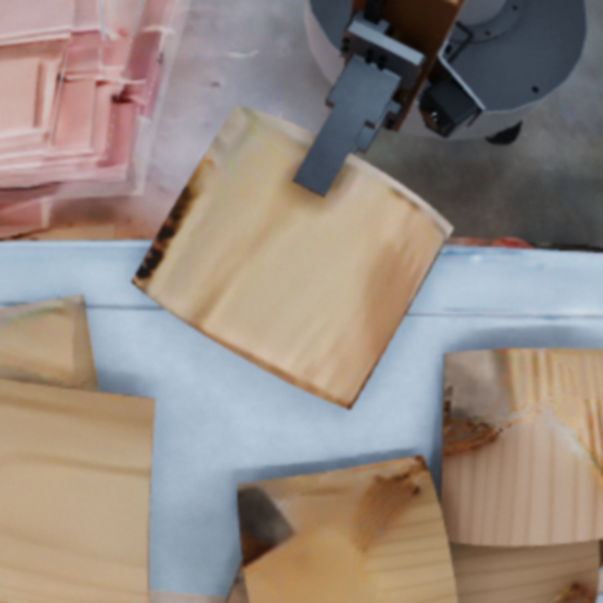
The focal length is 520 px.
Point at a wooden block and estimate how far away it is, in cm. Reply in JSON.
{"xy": [301, 249], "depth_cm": 23.3}
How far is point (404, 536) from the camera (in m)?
0.228
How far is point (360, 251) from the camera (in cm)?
23.7
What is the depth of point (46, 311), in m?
0.254
